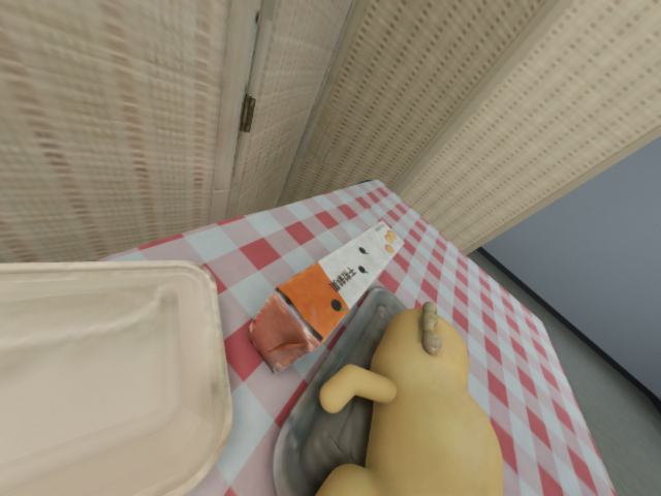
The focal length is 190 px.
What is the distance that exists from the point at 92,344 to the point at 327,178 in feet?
2.792

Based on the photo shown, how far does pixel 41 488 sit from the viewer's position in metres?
0.098

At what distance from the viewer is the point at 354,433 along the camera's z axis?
0.612ft

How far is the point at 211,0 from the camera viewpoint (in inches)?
7.48

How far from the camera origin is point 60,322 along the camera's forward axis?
14.1 centimetres

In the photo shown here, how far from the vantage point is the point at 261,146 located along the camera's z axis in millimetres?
421

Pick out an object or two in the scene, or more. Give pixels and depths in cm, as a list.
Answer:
- orange food box (309, 305): 14.1 cm
- yellow plush toy (420, 391): 16.0 cm

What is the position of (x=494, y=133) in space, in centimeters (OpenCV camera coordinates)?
(60.8, -42.4, 71.5)

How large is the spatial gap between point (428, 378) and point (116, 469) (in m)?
0.210

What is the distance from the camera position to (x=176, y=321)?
0.173 meters

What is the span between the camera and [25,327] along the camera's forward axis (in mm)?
133

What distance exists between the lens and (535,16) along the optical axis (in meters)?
0.543

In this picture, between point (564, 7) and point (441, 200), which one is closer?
point (564, 7)

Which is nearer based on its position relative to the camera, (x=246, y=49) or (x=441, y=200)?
(x=246, y=49)

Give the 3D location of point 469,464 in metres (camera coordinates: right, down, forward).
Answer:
(0.091, 0.141, 0.126)

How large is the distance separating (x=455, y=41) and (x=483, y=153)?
14.97 inches

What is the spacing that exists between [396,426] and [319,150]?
32.82 inches

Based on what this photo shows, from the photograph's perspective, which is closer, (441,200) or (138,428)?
(138,428)
